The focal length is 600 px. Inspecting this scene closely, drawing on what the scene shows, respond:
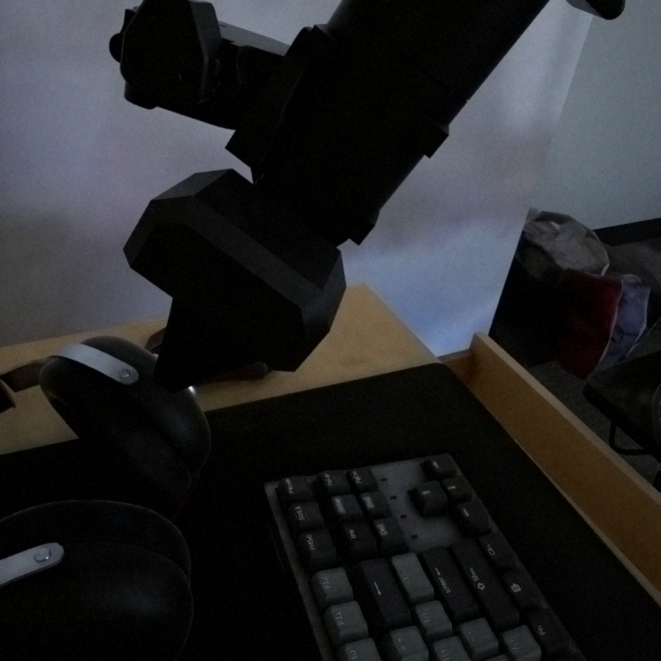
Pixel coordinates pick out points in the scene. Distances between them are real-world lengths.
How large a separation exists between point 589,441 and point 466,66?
1.416 feet

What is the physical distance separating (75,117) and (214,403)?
453 millimetres

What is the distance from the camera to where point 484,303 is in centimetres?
126.6

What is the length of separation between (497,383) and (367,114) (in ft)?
1.575

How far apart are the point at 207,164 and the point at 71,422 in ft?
1.728

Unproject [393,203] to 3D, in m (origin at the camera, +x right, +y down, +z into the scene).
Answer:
(0.105, -0.210, 1.002)

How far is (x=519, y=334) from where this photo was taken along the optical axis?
1938 mm

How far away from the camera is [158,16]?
0.612ft

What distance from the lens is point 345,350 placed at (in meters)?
0.526

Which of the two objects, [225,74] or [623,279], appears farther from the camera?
[623,279]

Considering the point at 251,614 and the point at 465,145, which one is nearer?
the point at 251,614

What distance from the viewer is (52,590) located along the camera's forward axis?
0.735 ft

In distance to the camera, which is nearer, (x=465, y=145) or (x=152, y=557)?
(x=152, y=557)

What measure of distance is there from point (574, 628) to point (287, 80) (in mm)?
323

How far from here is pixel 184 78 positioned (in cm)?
19.7

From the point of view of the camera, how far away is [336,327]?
21.74 inches

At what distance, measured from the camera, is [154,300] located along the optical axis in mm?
905

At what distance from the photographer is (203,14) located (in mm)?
190

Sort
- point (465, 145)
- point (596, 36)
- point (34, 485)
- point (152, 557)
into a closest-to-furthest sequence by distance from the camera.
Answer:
point (152, 557)
point (34, 485)
point (465, 145)
point (596, 36)

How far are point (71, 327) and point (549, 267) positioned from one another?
1.490m

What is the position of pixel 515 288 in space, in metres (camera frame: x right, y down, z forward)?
(0.580, -0.131, 1.898)

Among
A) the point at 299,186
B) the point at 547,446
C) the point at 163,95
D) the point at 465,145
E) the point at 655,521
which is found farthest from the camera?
the point at 465,145

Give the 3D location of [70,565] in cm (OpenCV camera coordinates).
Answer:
(-9.9, 9.0, 23.0)
